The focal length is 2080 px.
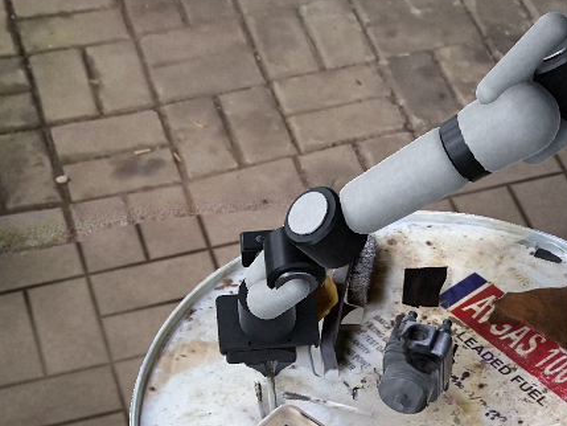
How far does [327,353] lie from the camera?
2.18 m

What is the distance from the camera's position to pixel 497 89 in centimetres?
188.8

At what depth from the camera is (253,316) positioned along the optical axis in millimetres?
2062

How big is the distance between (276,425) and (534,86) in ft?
1.46

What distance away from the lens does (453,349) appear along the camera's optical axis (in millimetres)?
2166

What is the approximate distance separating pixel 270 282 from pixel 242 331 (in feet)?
0.34

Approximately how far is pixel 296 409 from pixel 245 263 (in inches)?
6.63

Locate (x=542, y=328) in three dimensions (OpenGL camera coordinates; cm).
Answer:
(27.4, -12.2, -220.1)

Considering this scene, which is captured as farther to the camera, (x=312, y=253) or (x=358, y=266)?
(x=358, y=266)

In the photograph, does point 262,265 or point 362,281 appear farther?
point 362,281

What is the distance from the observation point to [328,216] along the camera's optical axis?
77.10 inches

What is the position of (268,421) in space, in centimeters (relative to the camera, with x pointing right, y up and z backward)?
(-1.4, -20.7, -206.8)

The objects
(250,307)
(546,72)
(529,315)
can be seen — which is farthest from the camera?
(529,315)

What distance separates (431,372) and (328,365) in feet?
0.43

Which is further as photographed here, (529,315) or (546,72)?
(529,315)

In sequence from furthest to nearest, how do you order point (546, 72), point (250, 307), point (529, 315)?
point (529, 315) > point (250, 307) > point (546, 72)

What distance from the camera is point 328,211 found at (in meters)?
1.96

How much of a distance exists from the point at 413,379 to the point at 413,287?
8.49 inches

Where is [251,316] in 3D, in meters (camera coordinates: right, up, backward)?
(-0.031, -0.103, -2.064)

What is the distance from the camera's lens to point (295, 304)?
2120 millimetres

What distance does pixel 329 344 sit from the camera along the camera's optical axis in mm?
2190

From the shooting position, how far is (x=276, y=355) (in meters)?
2.11

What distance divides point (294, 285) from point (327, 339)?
20.6cm
